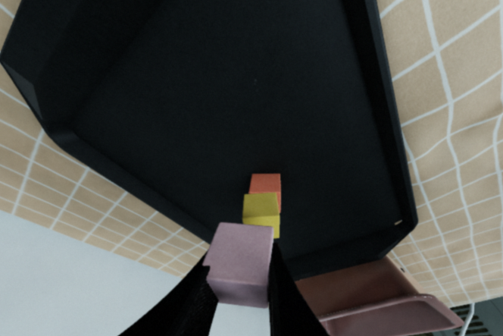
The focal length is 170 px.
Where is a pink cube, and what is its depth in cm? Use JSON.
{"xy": [235, 262], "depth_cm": 8.7}
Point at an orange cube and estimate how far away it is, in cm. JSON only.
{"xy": [257, 180], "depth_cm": 19.8}
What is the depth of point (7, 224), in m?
0.268
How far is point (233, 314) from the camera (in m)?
0.445
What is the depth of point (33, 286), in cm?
25.5
